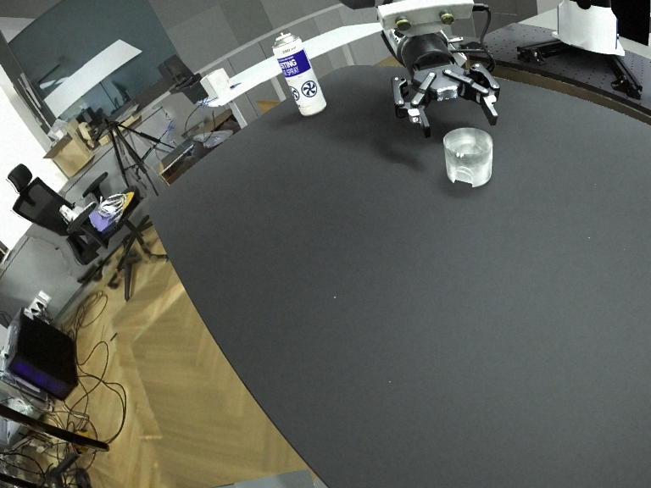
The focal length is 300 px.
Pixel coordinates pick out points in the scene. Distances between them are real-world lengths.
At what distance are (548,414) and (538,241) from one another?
16.7 cm

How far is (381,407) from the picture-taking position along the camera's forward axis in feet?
0.69

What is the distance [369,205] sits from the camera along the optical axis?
361 mm

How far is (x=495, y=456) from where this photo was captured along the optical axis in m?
0.15

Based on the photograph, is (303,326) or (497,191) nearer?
(303,326)

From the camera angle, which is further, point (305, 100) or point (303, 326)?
point (305, 100)

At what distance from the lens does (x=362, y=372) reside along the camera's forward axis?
0.772ft

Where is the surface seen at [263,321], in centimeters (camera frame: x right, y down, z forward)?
(-6.6, 8.2, 30.3)

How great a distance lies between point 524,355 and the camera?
192 millimetres

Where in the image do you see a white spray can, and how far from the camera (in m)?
(310, 96), 0.561 m

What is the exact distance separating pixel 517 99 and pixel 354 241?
410mm

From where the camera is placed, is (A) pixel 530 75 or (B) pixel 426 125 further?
(A) pixel 530 75

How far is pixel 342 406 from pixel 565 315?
0.21 meters

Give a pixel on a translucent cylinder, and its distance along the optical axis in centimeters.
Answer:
[475,169], 30.1 centimeters

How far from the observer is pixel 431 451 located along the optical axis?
6.86 inches

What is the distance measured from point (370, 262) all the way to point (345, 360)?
10.6 centimetres

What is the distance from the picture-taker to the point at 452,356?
0.712 ft

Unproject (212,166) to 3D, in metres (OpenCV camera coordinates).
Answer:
(-0.247, -0.169, 0.605)

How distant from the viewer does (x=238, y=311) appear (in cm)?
32.3
